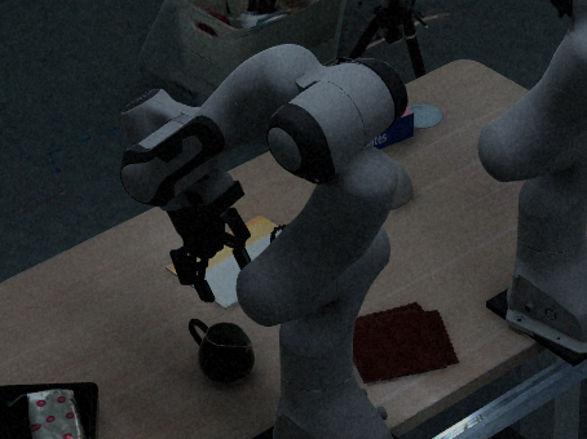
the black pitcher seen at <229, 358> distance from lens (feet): 14.9
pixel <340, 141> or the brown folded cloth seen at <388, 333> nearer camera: pixel <340, 141>
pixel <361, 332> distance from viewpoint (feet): 15.3
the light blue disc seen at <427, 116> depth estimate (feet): 16.8
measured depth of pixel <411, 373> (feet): 15.0
